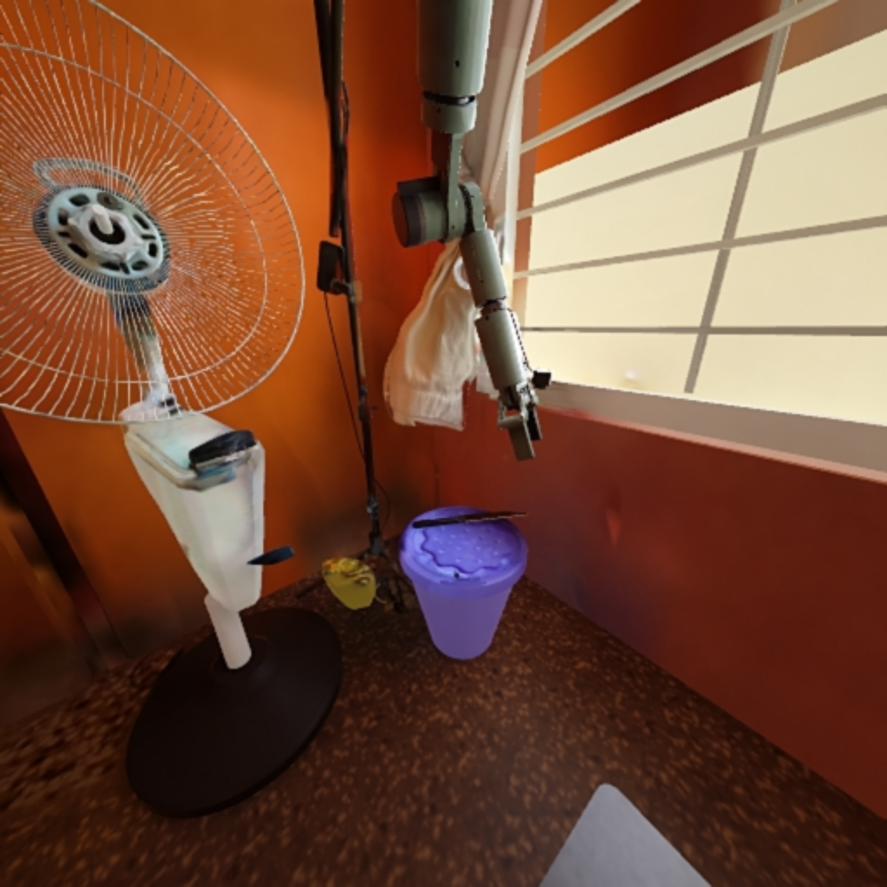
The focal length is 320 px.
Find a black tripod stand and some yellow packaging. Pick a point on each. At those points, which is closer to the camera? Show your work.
Black tripod stand: pixel (326, 23), depth ≈ 40.3 cm
Yellow packaging: pixel (352, 589), depth ≈ 63.7 cm
Depths: 40.3 < 63.7
Closer to the camera: black tripod stand
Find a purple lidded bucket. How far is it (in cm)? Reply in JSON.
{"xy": [463, 631], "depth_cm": 54.4}
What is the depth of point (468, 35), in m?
0.262
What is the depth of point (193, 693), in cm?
50.2
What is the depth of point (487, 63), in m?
0.485
